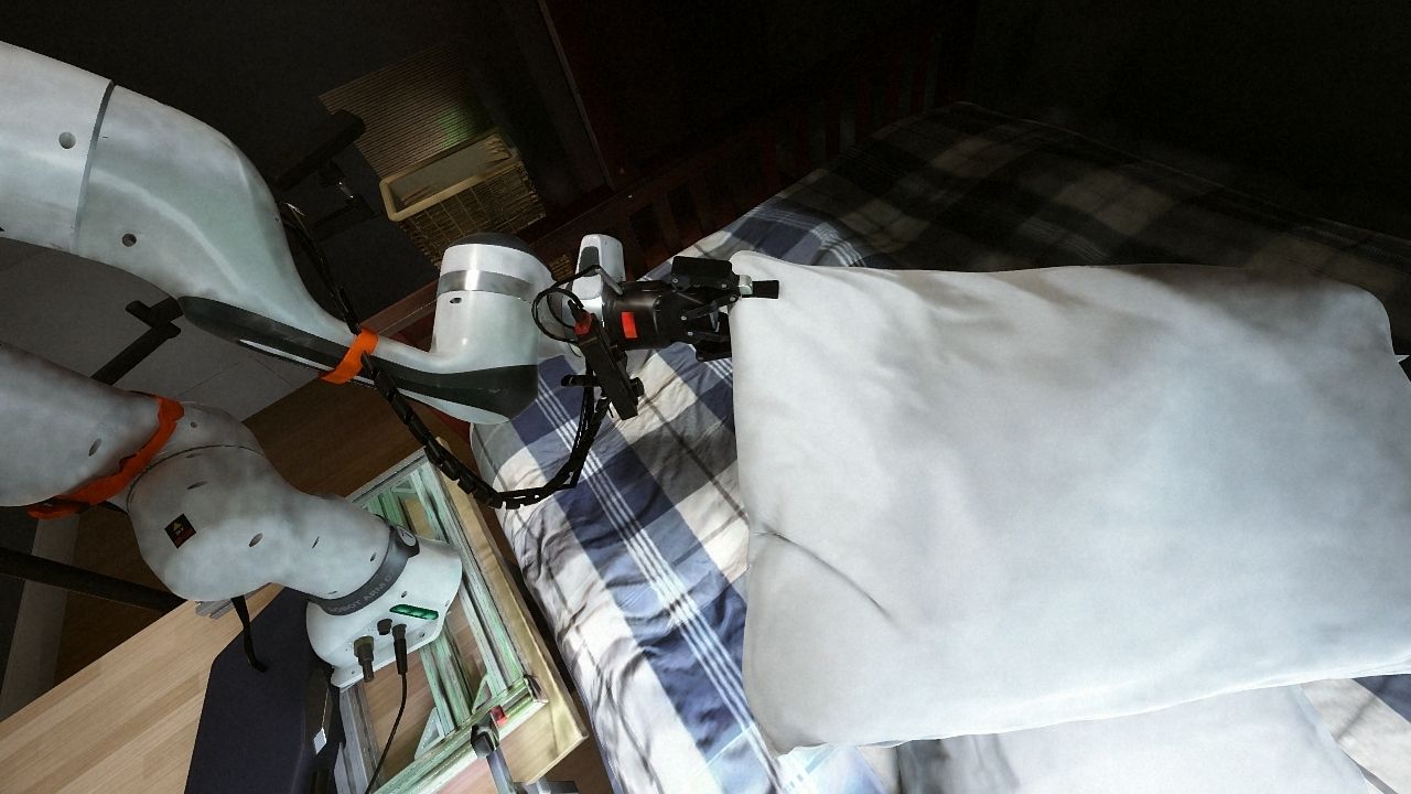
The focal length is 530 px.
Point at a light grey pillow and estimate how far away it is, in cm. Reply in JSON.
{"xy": [1018, 475], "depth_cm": 41.1}
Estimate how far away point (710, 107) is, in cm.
206.9
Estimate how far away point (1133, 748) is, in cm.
47.7
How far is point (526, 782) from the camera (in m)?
0.662
